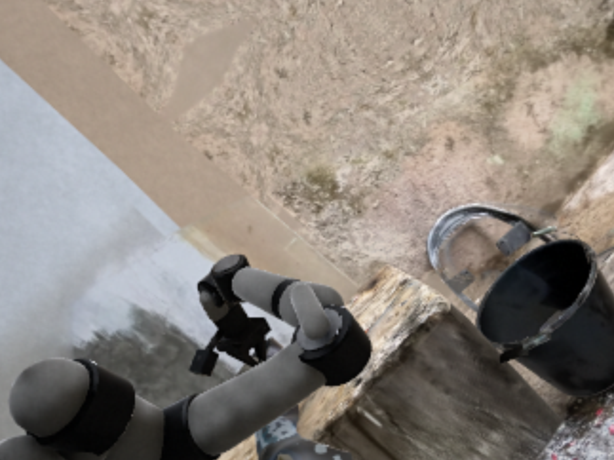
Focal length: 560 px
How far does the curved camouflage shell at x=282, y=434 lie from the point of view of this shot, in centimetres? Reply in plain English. The curved camouflage shell at x=282, y=434 sits about 102.3 cm away.
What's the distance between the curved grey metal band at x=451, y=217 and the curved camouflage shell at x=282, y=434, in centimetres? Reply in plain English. Close to 86.8 cm.
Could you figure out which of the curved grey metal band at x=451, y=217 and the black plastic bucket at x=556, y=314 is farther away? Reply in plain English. The curved grey metal band is more distant.
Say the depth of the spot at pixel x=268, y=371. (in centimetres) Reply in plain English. Estimated at 70.0 cm.
